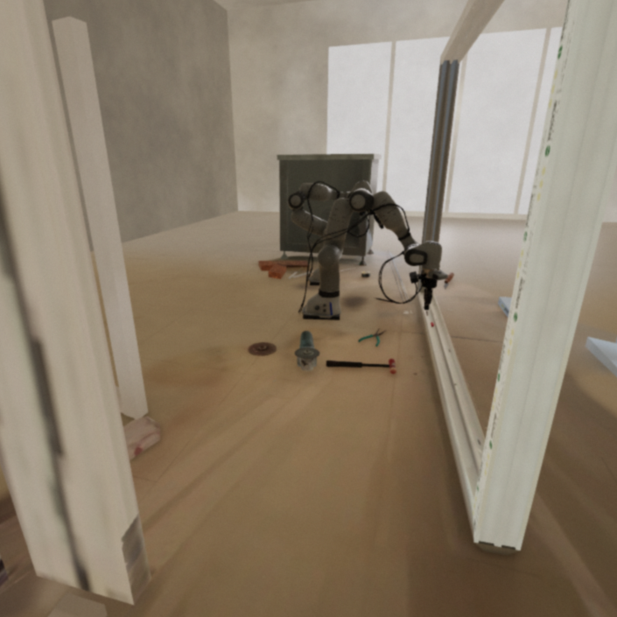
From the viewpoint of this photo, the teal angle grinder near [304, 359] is 158 cm away.
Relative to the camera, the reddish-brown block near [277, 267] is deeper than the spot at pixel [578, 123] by 243 cm.
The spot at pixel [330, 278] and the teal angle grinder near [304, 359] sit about 64 cm from each other.
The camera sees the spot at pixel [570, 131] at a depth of 60 cm.
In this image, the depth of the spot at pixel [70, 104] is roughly 99 cm.
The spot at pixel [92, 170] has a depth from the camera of 103 cm.
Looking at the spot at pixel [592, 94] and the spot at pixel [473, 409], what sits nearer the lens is the spot at pixel [592, 94].
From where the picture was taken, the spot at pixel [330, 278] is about 209 cm away.
